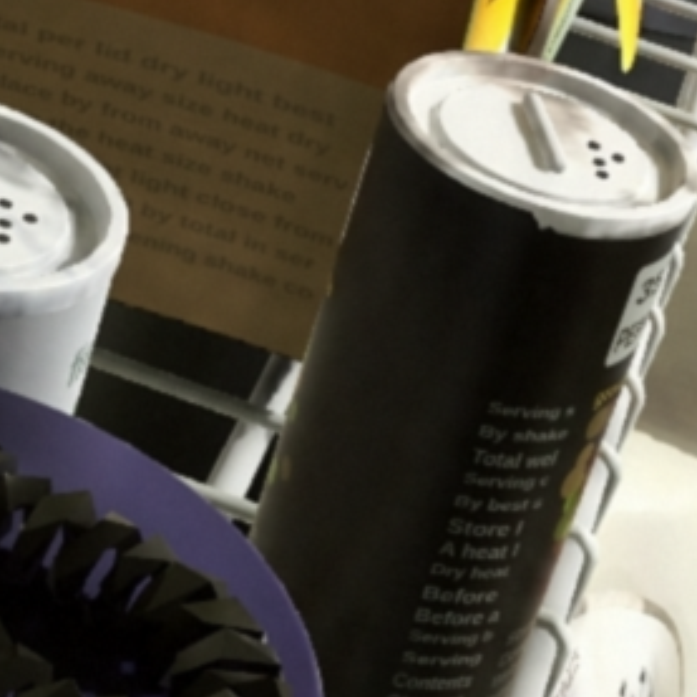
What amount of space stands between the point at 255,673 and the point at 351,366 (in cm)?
11.4

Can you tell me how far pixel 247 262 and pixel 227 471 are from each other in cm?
3.2

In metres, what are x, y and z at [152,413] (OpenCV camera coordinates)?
(-0.087, 0.029, 1.399)

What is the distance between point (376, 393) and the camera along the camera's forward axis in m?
0.398

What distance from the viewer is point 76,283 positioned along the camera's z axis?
342 millimetres

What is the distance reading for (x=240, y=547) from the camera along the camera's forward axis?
318 mm

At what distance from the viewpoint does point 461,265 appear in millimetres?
385

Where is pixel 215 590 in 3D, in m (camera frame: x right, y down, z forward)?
(-0.012, 0.023, 0.296)

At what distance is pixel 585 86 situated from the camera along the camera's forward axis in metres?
0.411

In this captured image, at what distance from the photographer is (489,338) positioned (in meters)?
0.389

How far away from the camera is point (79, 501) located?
11.81 inches

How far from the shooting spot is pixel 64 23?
46.6 centimetres

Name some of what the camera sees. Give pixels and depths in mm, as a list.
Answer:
- black cylindrical container (481, 195): 380 mm
- coiled hair tie (210, 668): 288 mm
